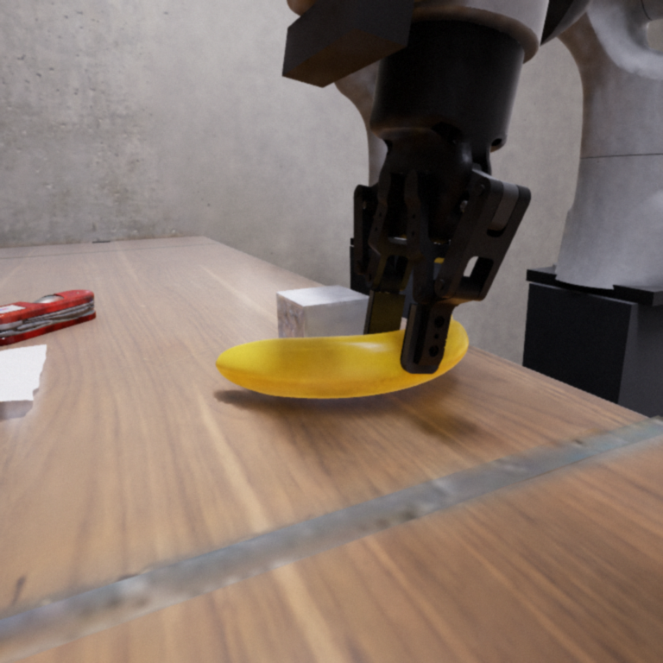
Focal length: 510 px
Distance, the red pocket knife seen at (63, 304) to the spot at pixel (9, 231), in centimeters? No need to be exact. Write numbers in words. eighty-nine centimetres
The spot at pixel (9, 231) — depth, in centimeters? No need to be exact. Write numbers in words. one hundred twenty centimetres
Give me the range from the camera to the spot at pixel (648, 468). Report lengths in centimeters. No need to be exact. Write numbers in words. twenty-three centimetres
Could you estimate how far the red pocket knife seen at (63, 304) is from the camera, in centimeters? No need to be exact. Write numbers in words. forty-eight centimetres
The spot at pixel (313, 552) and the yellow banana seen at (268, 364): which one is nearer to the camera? the spot at pixel (313, 552)
